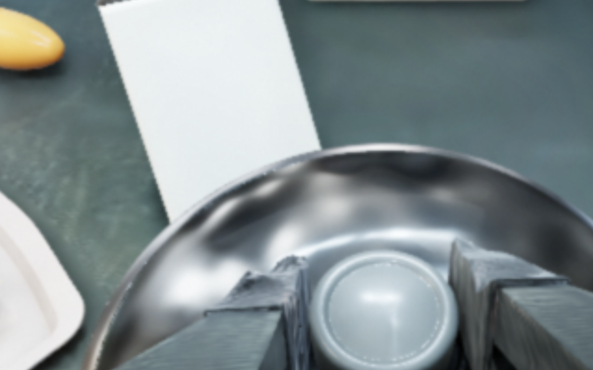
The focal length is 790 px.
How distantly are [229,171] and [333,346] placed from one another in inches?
8.83

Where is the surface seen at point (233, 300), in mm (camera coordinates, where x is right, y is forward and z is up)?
(-10, 124, -18)

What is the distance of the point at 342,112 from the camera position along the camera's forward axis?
0.47 meters

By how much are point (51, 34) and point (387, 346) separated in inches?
15.89

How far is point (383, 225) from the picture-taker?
166 mm

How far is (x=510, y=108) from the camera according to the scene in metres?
0.46

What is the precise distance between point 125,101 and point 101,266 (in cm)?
11.7

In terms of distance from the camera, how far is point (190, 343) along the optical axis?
0.346 ft

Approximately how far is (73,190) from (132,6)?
5.97 inches

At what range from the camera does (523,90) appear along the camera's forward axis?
0.47 m

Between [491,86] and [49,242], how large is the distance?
264mm

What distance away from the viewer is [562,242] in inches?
6.38

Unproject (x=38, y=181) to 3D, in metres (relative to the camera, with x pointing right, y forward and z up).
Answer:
(-0.141, 0.450, 0.002)

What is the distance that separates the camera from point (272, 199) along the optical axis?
17.4 centimetres

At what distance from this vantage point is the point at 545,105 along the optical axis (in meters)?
0.46

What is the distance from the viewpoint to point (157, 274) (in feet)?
0.55

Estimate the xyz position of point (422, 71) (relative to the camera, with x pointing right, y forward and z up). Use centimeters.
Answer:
(7.8, 48.1, 6.9)

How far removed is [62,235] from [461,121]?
0.748 ft
